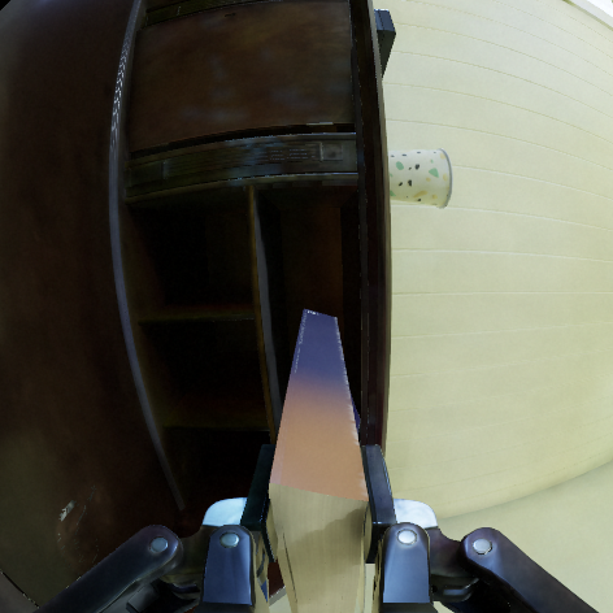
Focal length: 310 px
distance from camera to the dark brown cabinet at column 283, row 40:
226 millimetres.
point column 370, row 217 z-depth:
259 millimetres.
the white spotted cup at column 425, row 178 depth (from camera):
347 millimetres.
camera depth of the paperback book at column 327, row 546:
80 millimetres.
